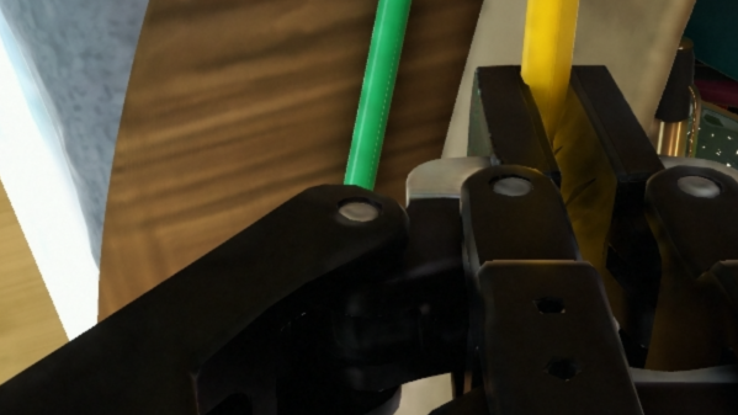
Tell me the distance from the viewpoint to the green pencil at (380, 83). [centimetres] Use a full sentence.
The camera is separated from the green pencil at (380, 83) by 29.4 centimeters.
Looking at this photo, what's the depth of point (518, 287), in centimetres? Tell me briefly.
The depth of point (518, 287) is 9.9 centimeters.
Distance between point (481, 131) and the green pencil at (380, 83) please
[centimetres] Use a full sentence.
The straight-line distance between point (481, 131) and the green pencil at (380, 83) is 14.1 centimeters.
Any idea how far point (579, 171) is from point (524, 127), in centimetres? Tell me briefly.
Going straight from point (579, 171) to point (524, 127) covers 1.1 centimeters.
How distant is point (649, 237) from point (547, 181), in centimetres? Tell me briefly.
The straight-line distance between point (547, 181) and point (649, 237) is 1.4 centimeters.
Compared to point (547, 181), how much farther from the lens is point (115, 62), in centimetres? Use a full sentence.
The depth of point (115, 62) minus the depth of point (547, 181) comes out to 64.4 centimeters.
